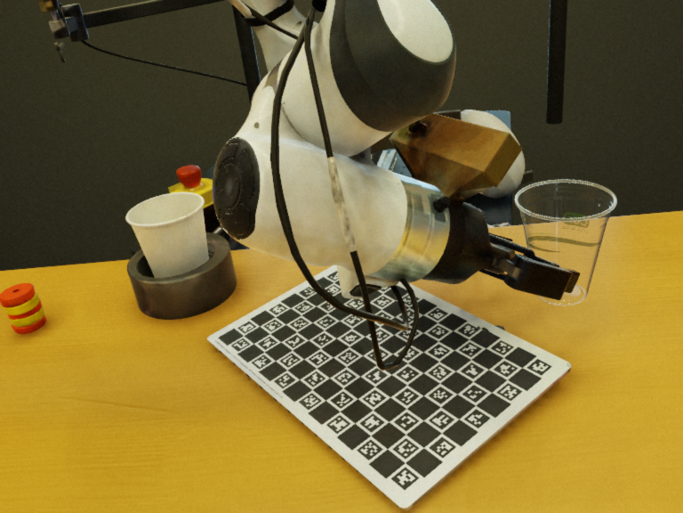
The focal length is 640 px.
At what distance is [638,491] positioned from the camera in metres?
0.45

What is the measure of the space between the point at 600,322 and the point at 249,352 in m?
0.34

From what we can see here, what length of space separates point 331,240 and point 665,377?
317 millimetres

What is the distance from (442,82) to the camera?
439 millimetres

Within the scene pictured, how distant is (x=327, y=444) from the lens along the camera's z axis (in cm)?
51.8

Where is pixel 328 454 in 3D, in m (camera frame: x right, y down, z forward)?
(-0.010, 0.159, 0.516)

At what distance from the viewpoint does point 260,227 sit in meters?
0.44

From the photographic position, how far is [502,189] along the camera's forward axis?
37.68 inches

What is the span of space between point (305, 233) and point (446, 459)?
0.20 metres

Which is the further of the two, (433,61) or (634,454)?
(634,454)

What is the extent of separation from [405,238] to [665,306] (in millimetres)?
312

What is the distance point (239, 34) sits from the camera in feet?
4.43

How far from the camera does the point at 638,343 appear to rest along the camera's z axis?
0.59m

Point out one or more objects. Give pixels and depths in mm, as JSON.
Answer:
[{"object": "white cup", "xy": [173, 232], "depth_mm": 708}, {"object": "checkered board", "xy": [382, 416], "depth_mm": 533}, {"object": "tape roll", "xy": [193, 299], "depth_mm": 719}]

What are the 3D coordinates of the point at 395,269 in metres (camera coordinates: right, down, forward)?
(0.043, 0.010, 0.514)

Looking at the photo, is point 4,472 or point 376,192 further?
point 4,472

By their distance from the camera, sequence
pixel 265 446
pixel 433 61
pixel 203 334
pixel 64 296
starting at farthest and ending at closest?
pixel 64 296
pixel 203 334
pixel 265 446
pixel 433 61

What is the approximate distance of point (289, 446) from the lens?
20.84 inches
